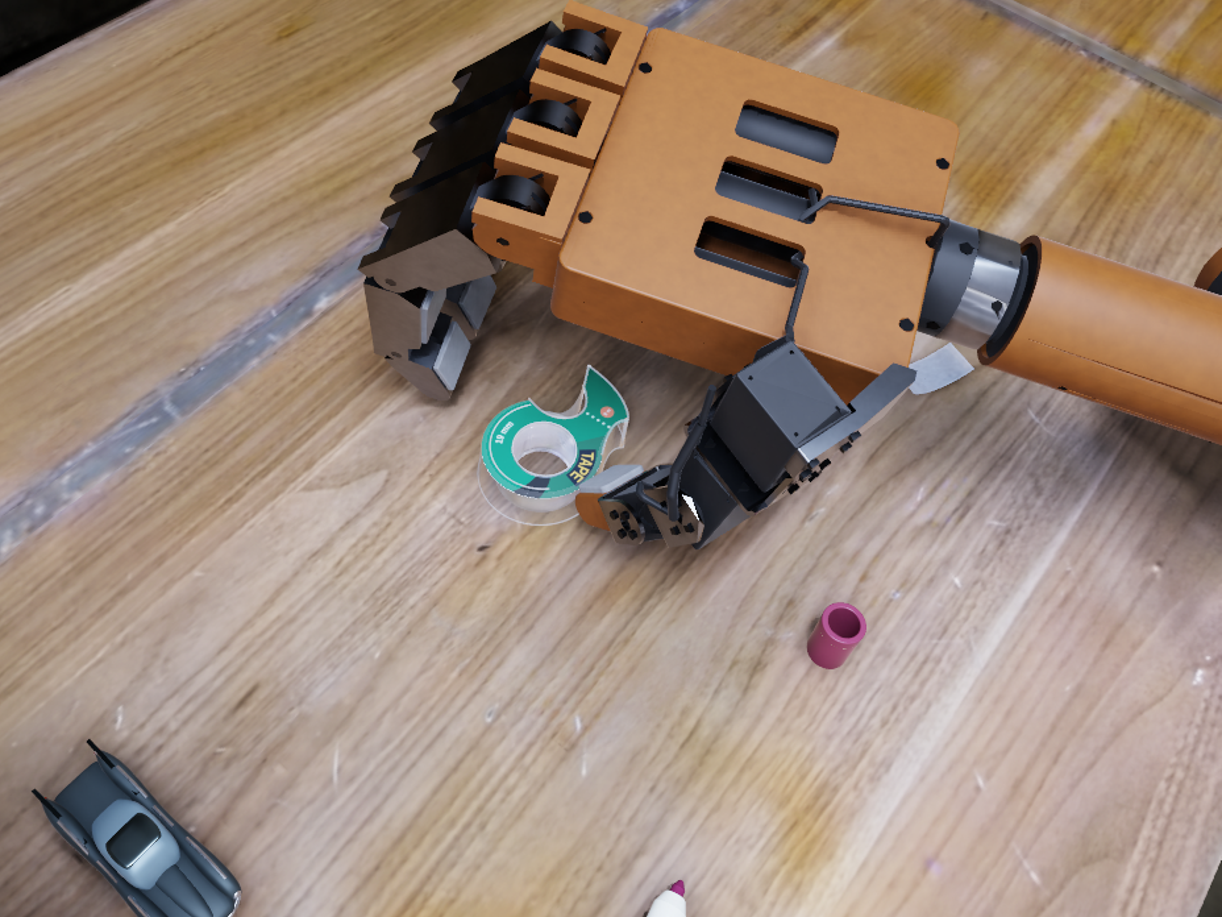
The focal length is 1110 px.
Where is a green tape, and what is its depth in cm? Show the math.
Position in the image: (549, 500)
Edges: (503, 515), (598, 371)
Size in the image = sqrt((598 - 503)^2 + (515 - 371)^2) = 173 px
Actual size: about 8.4 cm
Depth = focal length * actual size / size in the image = 1110 * 8.4 / 173 = 53.9 cm
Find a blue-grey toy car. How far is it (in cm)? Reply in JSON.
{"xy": [158, 875], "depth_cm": 39.7}
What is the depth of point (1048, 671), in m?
0.480
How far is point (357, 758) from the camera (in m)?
0.439
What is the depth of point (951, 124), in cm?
41.9
